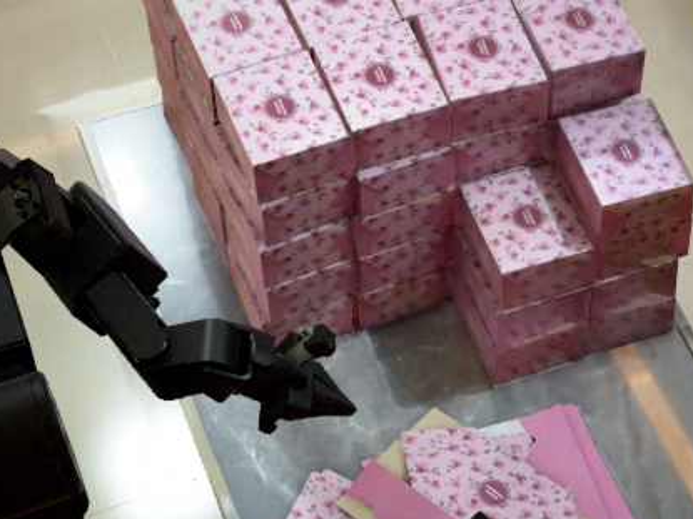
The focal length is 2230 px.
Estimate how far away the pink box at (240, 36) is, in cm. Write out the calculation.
Physical span ≈ 13.0 cm
Edges: (189, 62), (285, 14)
Span in the image = √((285 − 189)² + (62 − 14)²) = 107 px
Distance = focal length × physical span ÷ span in the image = 2230 × 13.0 ÷ 107 = 270.9 cm
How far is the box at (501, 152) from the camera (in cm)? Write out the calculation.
Physical span ≈ 11.0 cm
Edges: (454, 164), (542, 143)
Span in the image = √((542 − 454)² + (164 − 143)²) = 90 px
Distance = focal length × physical span ÷ span in the image = 2230 × 11.0 ÷ 90 = 272.6 cm
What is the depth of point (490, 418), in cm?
270.1
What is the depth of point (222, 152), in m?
2.610
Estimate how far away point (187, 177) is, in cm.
293.8
